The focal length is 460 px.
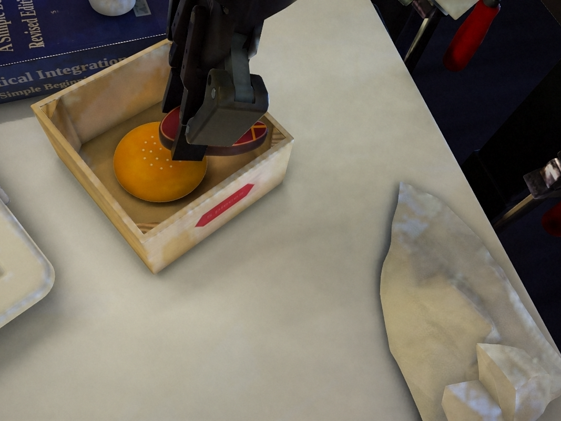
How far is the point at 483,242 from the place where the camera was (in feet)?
1.29

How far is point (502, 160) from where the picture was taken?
0.53 meters

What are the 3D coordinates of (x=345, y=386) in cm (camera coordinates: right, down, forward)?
(4.6, 12.5, 32.6)

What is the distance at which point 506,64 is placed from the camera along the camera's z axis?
1593 millimetres

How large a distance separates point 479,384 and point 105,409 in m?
0.23

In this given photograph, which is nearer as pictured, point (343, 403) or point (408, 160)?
point (343, 403)

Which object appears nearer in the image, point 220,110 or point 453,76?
point 220,110

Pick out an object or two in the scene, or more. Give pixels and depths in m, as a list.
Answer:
- crumpled off-white sheet (458, 351): 0.308 m

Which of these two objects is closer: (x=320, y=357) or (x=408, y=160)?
(x=320, y=357)

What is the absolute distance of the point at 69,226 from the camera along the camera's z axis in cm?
35.4

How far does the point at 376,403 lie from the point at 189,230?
180 mm

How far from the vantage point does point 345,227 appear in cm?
38.3

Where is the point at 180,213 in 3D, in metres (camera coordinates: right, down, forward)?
(-0.065, 0.002, 0.301)

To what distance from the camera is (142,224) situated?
0.30m

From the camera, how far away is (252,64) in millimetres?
449

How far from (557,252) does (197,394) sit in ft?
4.18

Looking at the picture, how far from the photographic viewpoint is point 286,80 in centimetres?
44.6

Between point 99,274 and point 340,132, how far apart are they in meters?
0.24
